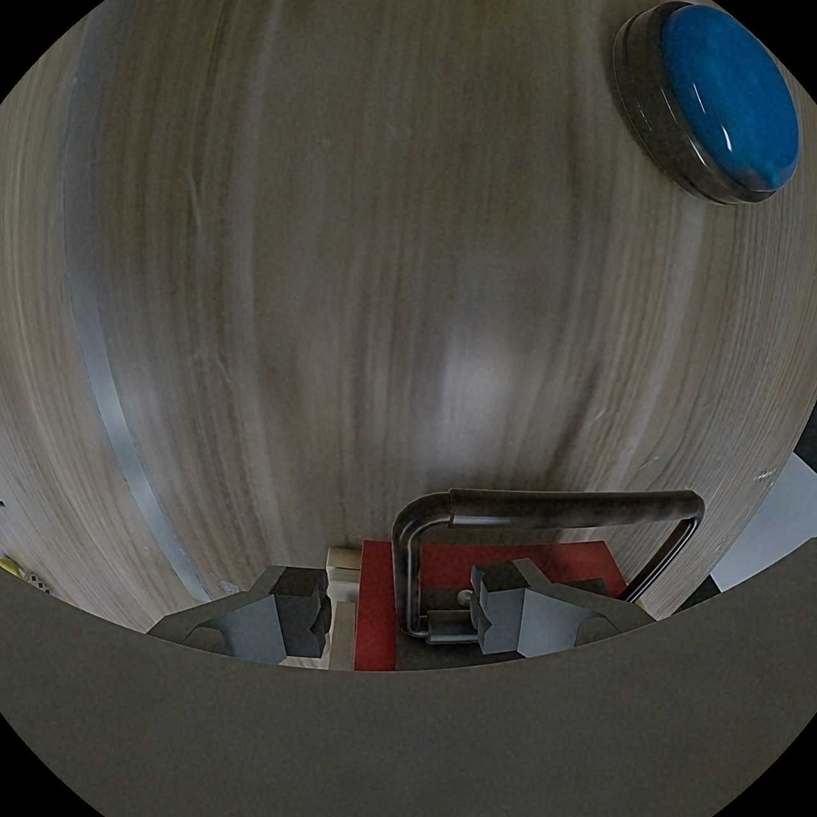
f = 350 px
Q1. Is the point at (286, 505) at a distance of less than 20 centimetres from the tips of the gripper fingers?
A) Yes
B) No
A1. A

Q2. Fingertips: closer than 11 centimetres to the point at (97, 525)?
A) No
B) Yes
A2. A

Q3. Is the point at (434, 635) sitting left or right of the fingertips?
A) left
B) right
A3. B

